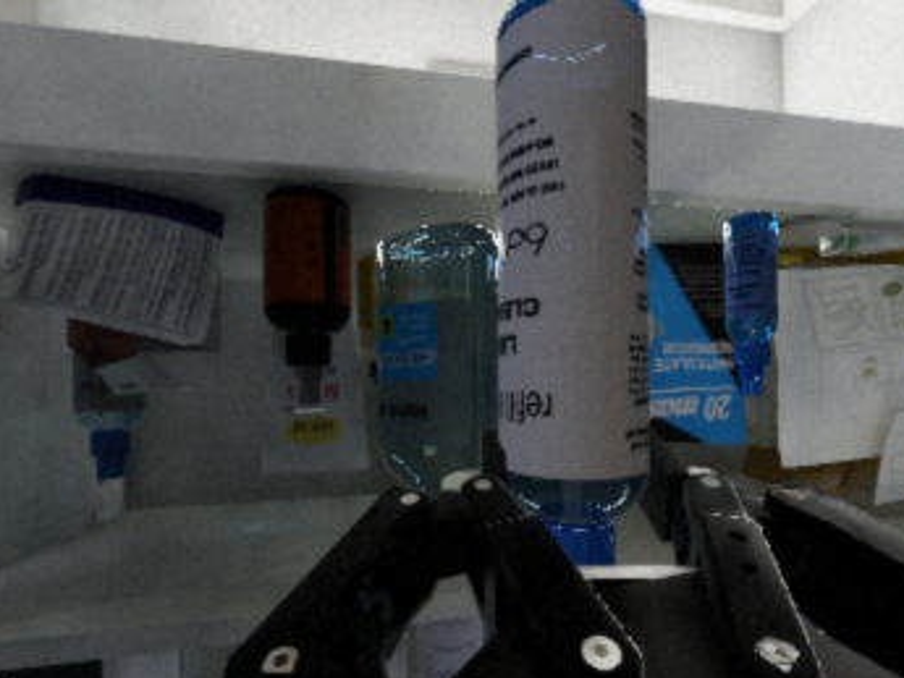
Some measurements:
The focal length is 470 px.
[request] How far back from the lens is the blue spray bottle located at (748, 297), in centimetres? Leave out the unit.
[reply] 32
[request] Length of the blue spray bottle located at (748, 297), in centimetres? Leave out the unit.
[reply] 9
